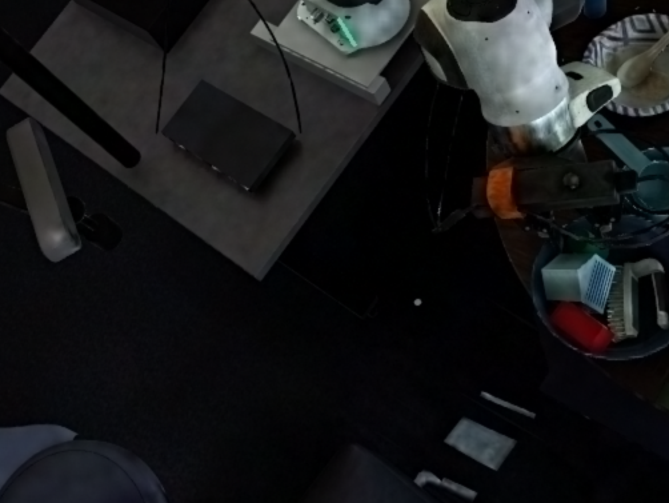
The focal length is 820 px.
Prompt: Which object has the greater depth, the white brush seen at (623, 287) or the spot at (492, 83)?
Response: the white brush seen at (623, 287)

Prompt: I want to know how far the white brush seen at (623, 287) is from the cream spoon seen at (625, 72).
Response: 303 mm

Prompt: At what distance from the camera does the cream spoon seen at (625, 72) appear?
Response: 1113 mm

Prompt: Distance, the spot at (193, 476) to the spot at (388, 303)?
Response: 719 mm

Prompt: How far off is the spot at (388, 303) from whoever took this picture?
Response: 2268 mm

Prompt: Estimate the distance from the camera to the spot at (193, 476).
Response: 2257 mm

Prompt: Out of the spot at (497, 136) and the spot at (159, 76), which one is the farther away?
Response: the spot at (159, 76)

